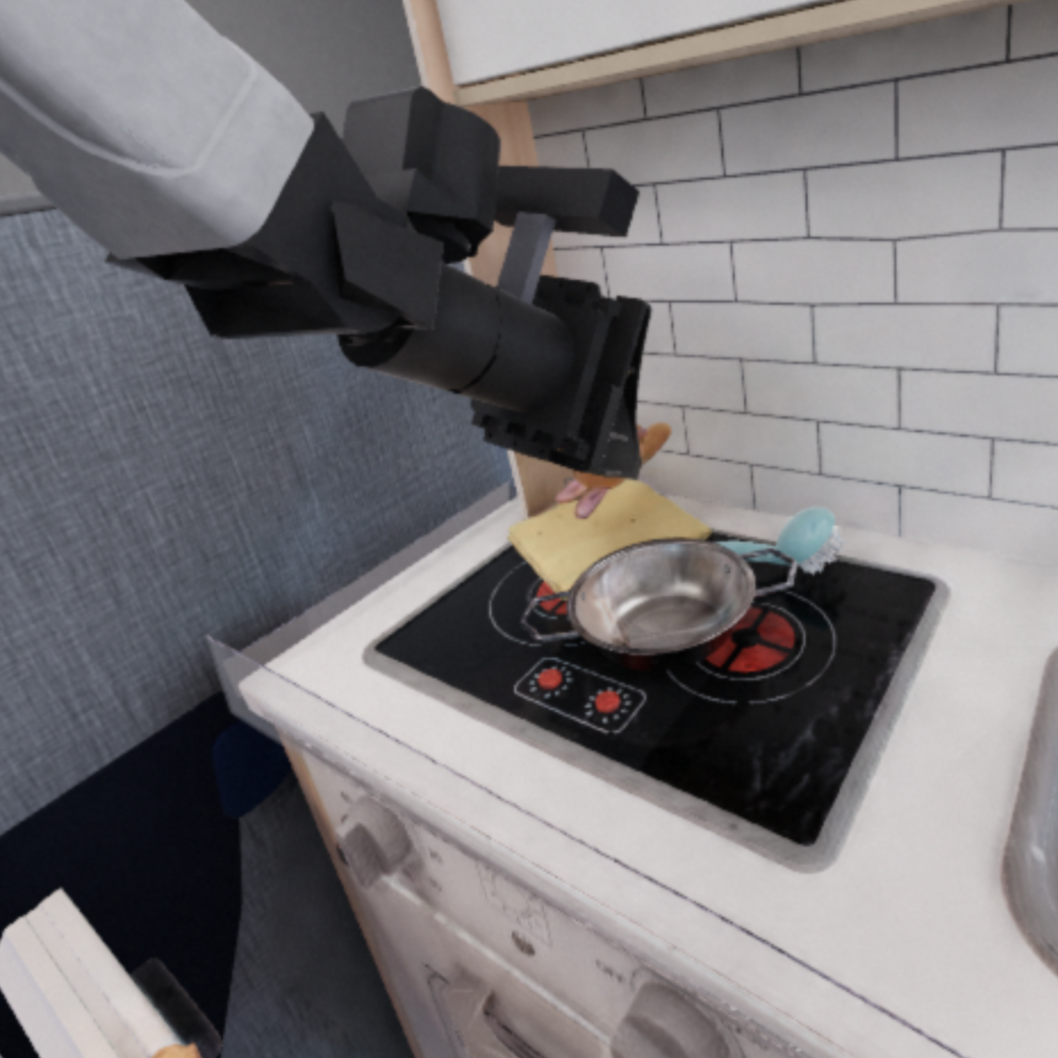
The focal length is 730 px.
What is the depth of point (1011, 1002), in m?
0.219
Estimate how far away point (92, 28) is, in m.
0.182
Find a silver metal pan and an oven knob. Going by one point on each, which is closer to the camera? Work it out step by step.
Silver metal pan: pixel (697, 583), depth ≈ 41.9 cm
Oven knob: pixel (651, 1018), depth ≈ 26.7 cm
Depths: 26.7 < 41.9
Closer: oven knob
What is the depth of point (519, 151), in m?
0.485
